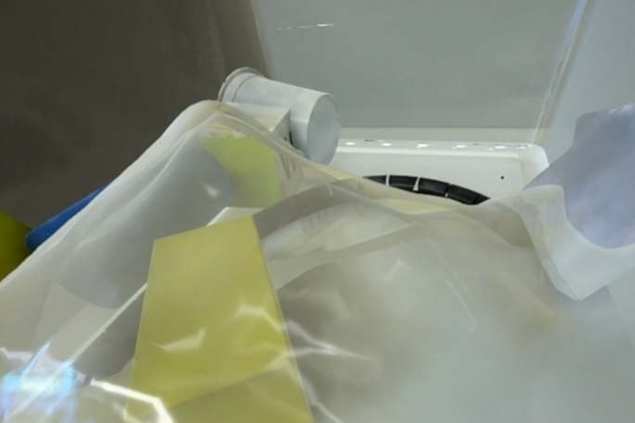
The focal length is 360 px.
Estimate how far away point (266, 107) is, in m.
0.162
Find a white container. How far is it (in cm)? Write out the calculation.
Pixel: (320, 122)
Endpoints: (225, 80), (339, 136)
Span in the image = √((339 - 225)² + (136 - 80)²) = 127 px
Physical span ≈ 6.0 cm
Distance = focal length · physical span / span in the image = 360 · 6.0 / 127 = 17.0 cm
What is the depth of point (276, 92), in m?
0.166
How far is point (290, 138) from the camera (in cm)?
16.3
